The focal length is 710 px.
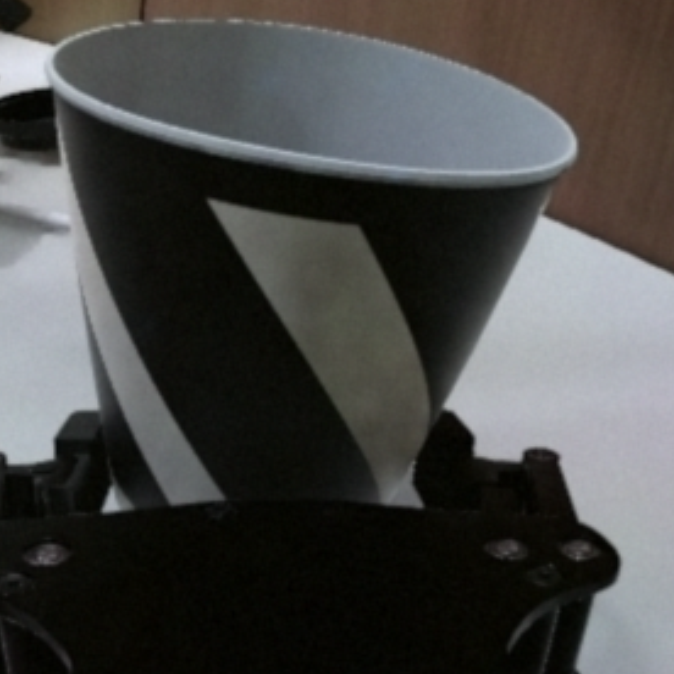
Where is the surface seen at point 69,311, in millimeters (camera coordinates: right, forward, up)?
(-96, 244, 9)

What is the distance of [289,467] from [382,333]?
30mm

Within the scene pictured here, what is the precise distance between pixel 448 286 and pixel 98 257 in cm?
5.0

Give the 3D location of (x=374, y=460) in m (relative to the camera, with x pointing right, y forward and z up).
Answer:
(0.007, 0.119, -0.021)

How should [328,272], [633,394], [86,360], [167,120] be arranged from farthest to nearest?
[633,394] > [86,360] > [167,120] > [328,272]

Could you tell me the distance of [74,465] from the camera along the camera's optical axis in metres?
0.125

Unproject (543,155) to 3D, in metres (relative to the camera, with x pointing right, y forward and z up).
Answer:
(0.037, 0.120, 0.032)

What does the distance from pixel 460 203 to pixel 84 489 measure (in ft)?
0.275

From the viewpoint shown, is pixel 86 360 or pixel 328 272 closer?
pixel 328 272

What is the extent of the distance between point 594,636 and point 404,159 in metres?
0.126

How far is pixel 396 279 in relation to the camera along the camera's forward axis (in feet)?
0.295

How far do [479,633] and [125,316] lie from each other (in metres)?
0.065

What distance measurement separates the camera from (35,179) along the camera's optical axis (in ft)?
1.117

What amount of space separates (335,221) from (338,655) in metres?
0.048

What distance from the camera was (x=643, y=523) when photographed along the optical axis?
0.203 metres

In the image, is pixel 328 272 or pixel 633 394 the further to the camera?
pixel 633 394

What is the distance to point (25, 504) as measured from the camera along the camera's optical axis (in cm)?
12.0

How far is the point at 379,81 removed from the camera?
151 mm

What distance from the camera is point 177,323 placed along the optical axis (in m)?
0.096

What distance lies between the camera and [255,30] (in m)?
0.145

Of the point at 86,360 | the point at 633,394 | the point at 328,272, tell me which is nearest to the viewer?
the point at 328,272

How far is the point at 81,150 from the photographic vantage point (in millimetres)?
90
